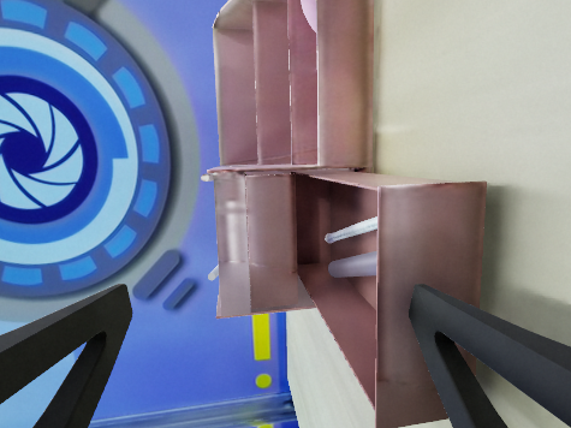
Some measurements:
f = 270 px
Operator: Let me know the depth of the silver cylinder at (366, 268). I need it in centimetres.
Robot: The silver cylinder at (366, 268) sits about 16.6 centimetres away.
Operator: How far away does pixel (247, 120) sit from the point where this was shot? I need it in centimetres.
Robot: It's roughly 32.1 centimetres from the lens.
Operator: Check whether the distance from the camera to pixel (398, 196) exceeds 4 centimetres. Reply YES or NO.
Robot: YES
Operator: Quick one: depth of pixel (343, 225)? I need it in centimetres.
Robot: 23.0 centimetres from the camera.
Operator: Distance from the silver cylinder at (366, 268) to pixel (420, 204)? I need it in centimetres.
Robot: It's about 7.8 centimetres.
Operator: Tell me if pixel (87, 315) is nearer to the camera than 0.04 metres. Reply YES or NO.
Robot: NO
